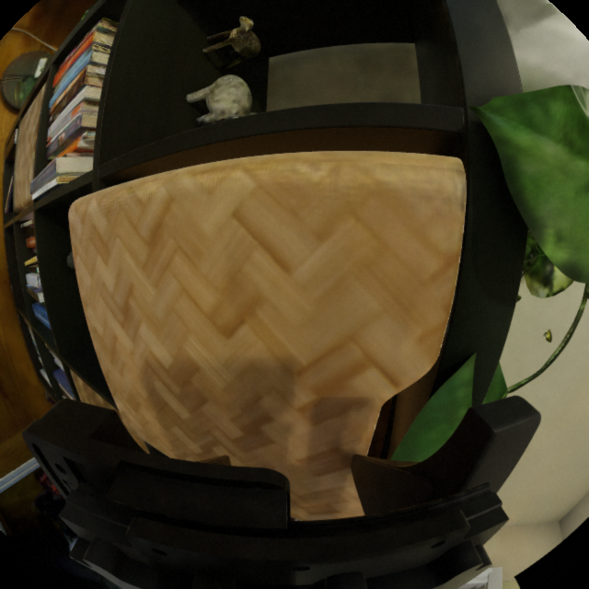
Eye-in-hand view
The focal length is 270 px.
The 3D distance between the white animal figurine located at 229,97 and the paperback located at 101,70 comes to 25.7 centimeters.
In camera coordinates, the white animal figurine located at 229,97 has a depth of 29.5 centimeters.
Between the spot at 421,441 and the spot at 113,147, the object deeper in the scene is the spot at 113,147.
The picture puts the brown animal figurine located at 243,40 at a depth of 27.6 centimeters.
